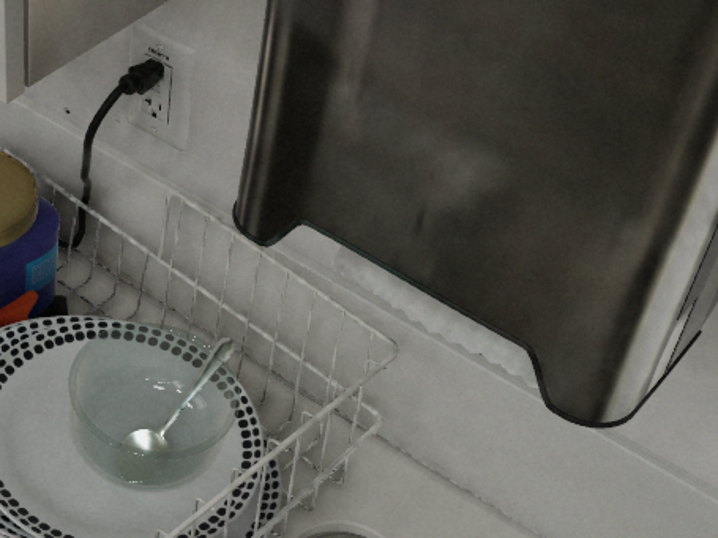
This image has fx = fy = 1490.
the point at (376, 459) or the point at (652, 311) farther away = point at (376, 459)
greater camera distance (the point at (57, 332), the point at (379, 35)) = point at (57, 332)
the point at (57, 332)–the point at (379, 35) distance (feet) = 1.7
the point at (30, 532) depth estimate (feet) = 4.0
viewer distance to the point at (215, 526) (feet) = 4.1
